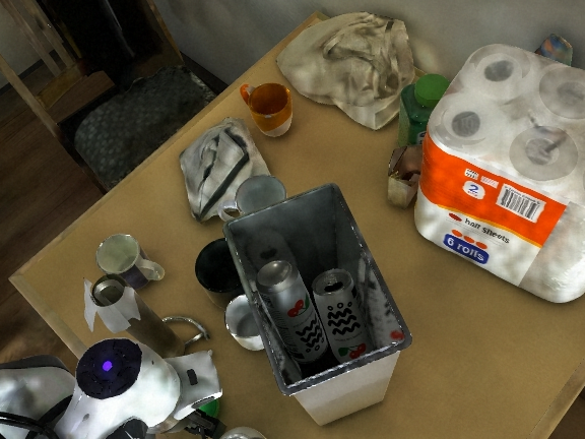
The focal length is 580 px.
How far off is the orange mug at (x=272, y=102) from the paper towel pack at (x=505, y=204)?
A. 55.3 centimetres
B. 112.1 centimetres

A

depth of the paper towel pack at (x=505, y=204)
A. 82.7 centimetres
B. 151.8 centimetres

A

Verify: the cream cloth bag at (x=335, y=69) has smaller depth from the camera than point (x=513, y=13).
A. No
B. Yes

A

